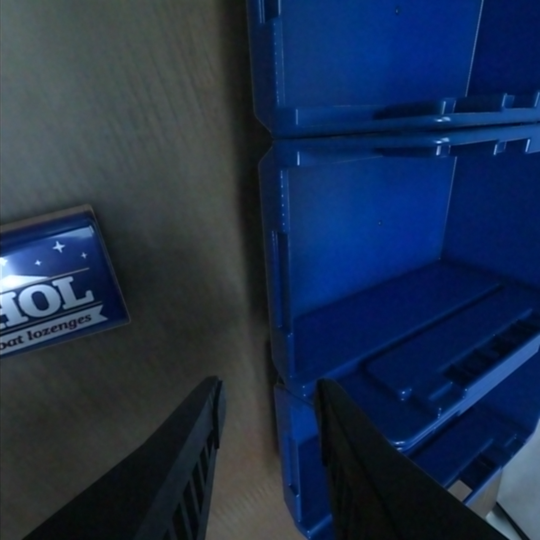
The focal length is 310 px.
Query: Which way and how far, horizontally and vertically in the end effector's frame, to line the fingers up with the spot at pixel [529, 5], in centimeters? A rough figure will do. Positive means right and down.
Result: 13, -13
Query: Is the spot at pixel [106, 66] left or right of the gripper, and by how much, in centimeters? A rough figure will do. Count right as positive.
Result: -5
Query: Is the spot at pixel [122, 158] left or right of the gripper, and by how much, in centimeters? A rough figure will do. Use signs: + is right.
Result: -5
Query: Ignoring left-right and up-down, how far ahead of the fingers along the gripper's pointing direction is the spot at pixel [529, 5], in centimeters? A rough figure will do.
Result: 12
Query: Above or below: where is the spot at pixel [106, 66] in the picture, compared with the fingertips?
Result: above
